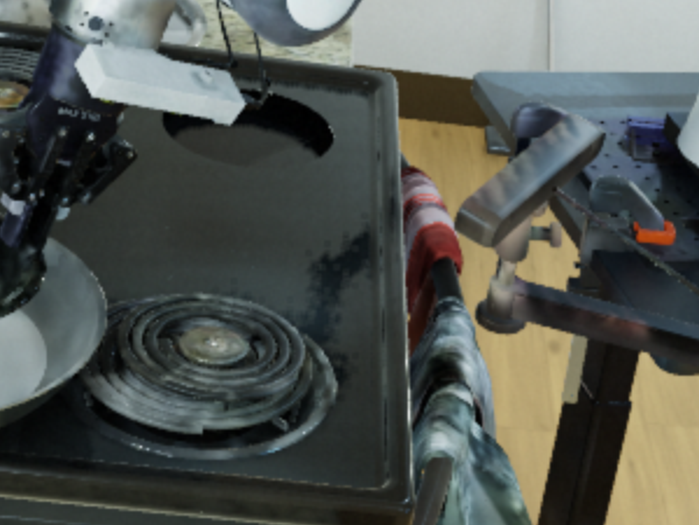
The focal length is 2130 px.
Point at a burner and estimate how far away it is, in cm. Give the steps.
Position in the image: (229, 348)
Edge pixels: (122, 317), (295, 375)
Size in the image = sqrt((295 - 122)**2 + (375 - 317)**2) = 182 px
Actual size ~ 15.2 cm
Distance = focal length * actual size / size in the image = 2130 * 15.2 / 182 = 177.9 cm
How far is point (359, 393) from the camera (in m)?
1.73
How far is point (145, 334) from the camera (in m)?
1.72
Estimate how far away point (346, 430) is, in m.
1.68
